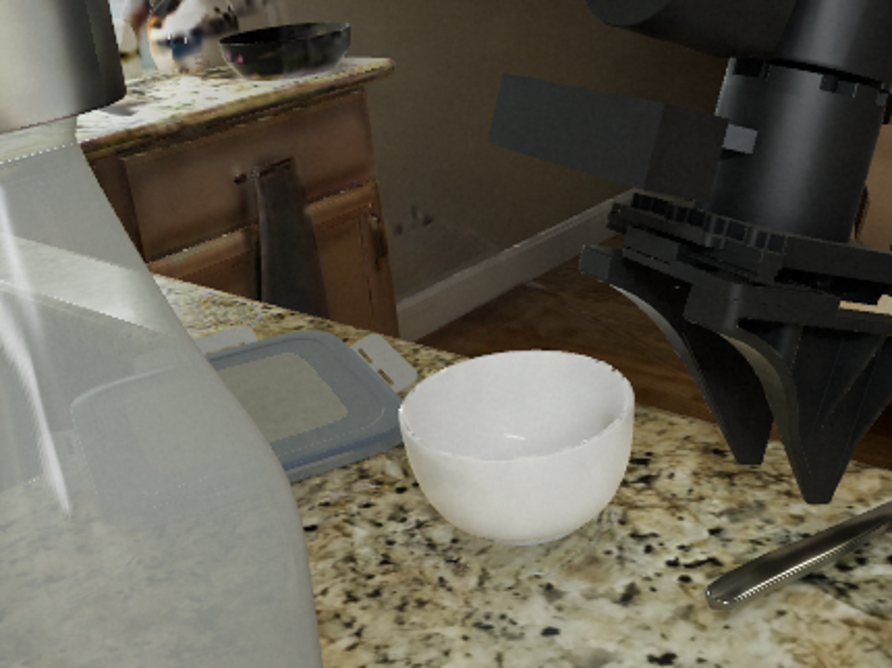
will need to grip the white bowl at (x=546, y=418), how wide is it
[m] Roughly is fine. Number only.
0.10
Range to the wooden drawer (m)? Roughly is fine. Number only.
1.70
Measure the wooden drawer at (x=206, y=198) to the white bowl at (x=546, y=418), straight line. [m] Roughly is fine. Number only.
1.25
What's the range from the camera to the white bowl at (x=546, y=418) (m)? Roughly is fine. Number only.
0.55
